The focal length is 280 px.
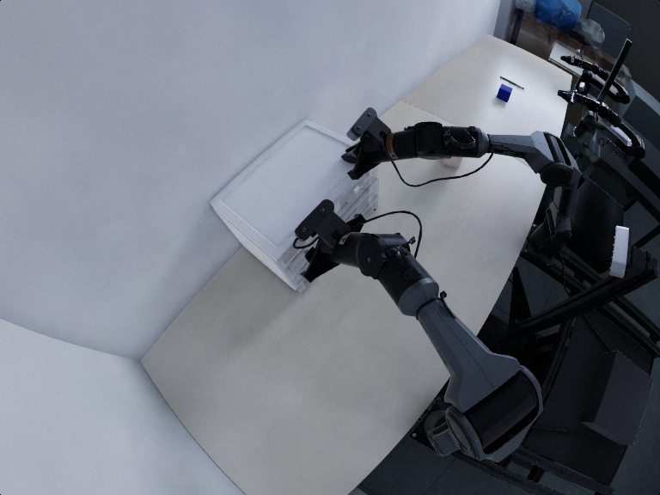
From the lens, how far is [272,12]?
43.5 cm

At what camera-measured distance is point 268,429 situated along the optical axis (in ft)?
1.992

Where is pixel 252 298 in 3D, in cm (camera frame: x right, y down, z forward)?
(-21.9, 14.4, 76.9)

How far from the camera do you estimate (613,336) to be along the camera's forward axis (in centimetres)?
56.4

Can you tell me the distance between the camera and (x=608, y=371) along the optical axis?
483 millimetres

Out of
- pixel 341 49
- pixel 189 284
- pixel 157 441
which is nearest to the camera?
pixel 157 441

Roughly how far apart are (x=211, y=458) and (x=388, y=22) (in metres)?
1.405

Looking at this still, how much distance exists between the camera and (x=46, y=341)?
37.9 cm

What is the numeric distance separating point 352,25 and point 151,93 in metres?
0.564

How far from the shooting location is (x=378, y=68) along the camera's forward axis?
2.730 ft

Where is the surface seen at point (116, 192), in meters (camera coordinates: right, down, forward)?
(-0.402, -0.103, 0.422)

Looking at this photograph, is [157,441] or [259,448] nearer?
[157,441]

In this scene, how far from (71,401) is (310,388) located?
1.839ft

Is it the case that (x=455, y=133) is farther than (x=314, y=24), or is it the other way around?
(x=314, y=24)

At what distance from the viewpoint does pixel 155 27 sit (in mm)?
296

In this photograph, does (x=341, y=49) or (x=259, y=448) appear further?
(x=341, y=49)

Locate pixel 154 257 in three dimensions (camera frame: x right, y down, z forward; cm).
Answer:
(-41.7, 2.3, 58.5)

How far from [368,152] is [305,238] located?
23.8cm

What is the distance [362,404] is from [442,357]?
434 millimetres

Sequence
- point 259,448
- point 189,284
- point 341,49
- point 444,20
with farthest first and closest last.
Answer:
1. point 444,20
2. point 189,284
3. point 341,49
4. point 259,448

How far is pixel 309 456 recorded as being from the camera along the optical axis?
1.862ft

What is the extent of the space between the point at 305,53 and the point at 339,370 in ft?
2.581

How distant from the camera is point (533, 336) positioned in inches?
37.97
